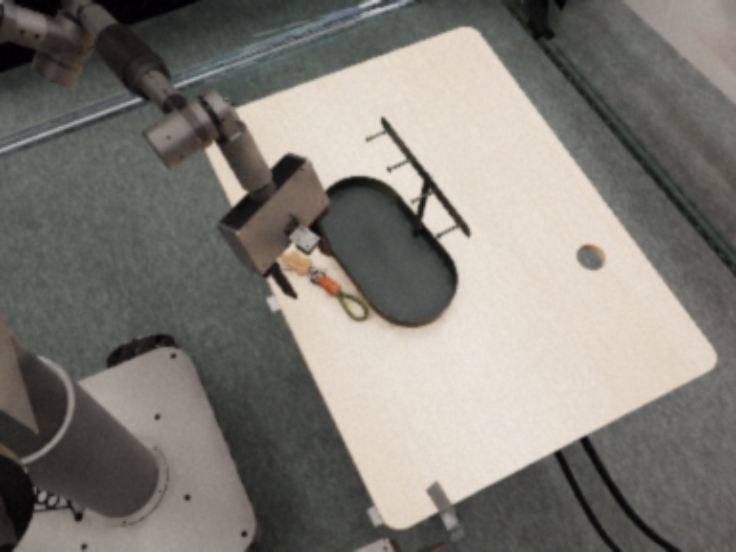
> Looking at this photo, what's the depth of the spot at (583, 288)? Measure in m. Digits only.
1.19
> i need the depth for the keychain @ (322, 282)
Measure in m. Digits only.
1.16
> Work out whether the spot at (683, 420) or the dark key stand @ (414, 263) is the more distant one.
spot at (683, 420)
> Let me check the distance from the keychain @ (322, 282) to the spot at (574, 334). Measure in m. Digits only.
0.42
> Depth-wise, how much farther is the spot at (614, 432) than the spot at (211, 453)? Measure in m. Digits only.
0.38
